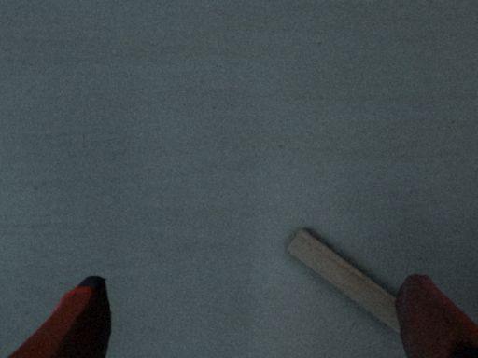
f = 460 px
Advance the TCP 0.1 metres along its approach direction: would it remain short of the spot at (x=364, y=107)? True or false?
true
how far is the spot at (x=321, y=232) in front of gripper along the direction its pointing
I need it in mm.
139 millimetres
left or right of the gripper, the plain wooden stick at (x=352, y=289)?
right
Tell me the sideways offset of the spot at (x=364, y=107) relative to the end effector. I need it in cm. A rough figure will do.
8 centimetres right
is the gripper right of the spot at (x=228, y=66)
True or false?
true
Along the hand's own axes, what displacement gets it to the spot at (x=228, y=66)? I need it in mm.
12 millimetres left, 21 millimetres up, 198 millimetres forward
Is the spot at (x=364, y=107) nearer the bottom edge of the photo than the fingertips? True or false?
false
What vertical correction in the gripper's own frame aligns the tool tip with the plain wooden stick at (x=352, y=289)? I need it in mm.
100 millimetres down
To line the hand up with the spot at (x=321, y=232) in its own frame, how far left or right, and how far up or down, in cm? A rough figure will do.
5 centimetres right, 7 centimetres down
